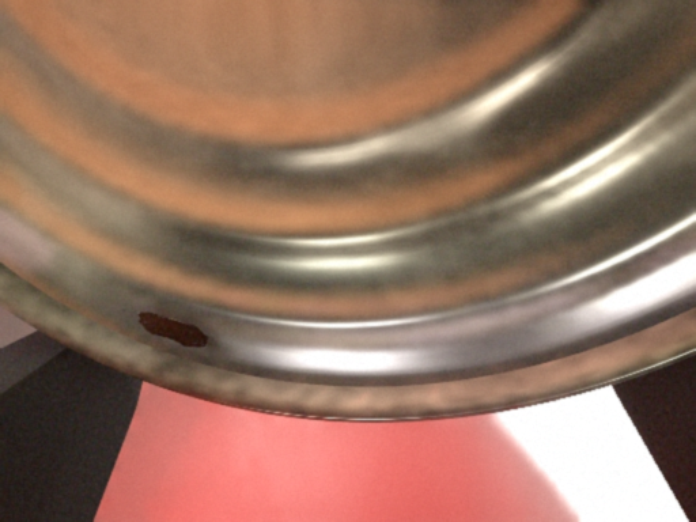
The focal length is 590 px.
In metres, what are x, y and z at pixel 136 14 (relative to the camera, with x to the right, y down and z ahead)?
(-0.024, -0.028, 0.067)

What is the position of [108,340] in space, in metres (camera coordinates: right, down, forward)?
(-0.032, 0.011, 0.079)

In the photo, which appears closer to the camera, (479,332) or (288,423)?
(479,332)

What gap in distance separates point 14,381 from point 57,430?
0.035ft

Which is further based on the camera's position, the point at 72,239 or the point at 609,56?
the point at 72,239

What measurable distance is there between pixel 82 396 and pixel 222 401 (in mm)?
23

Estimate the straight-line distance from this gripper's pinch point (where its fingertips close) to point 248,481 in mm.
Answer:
141

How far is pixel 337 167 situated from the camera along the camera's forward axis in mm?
65

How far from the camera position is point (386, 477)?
211 mm

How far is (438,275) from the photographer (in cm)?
6.6

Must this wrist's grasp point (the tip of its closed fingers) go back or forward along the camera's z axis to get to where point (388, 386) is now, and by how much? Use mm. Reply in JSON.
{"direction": "back", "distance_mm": 40}

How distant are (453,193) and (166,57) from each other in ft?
0.117

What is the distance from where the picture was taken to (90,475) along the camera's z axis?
0.280ft

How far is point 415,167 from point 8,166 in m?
0.053

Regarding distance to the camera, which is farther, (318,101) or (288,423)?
(288,423)

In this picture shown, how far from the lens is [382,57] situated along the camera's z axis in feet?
0.200

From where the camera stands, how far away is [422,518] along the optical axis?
0.697ft

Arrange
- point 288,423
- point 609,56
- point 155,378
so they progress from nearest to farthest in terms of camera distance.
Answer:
point 609,56, point 155,378, point 288,423

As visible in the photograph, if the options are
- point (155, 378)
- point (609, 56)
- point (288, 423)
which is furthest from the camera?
point (288, 423)

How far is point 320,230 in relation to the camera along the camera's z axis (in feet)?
0.222

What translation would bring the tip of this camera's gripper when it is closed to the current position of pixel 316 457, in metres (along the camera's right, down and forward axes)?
(-0.016, 0.062, 0.104)

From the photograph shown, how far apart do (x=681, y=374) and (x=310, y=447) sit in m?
0.152

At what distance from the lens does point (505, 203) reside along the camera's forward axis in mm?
61

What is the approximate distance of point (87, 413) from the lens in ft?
0.276

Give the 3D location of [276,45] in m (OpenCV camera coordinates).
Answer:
(-0.008, -0.023, 0.063)

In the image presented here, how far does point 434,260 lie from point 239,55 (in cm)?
3.1

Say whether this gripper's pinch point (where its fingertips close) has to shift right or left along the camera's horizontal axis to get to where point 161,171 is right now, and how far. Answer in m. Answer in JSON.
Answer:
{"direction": "left", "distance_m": 0.027}
